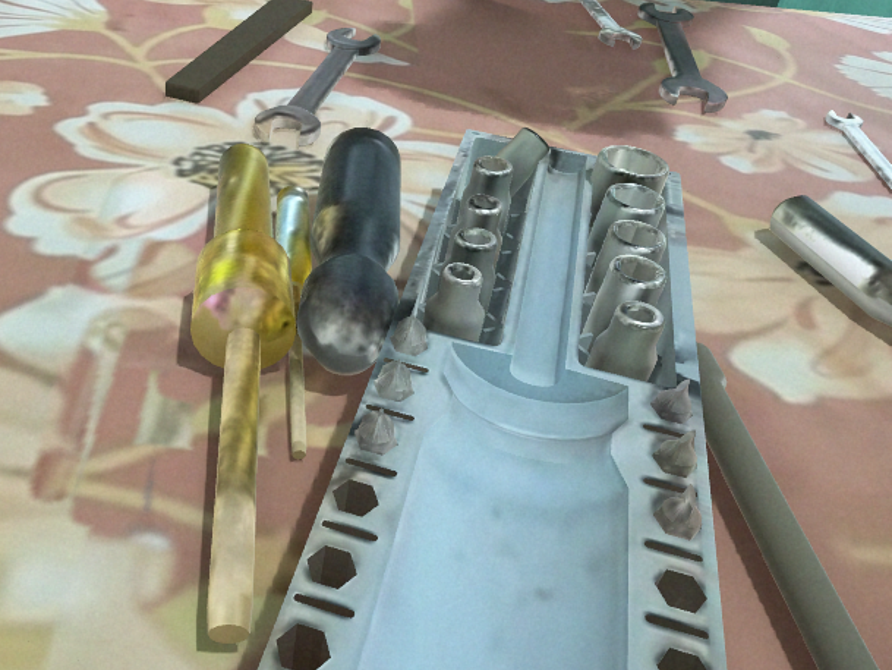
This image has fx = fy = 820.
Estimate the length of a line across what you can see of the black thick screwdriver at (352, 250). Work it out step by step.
Physical size ≈ 2.1 cm
Edge pixels: (310, 244), (396, 258)
Size in the image = √((396 - 310)² + (258 - 244)²) = 87 px
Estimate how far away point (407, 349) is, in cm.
15.3
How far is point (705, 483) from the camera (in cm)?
13.5
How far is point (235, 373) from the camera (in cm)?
15.7
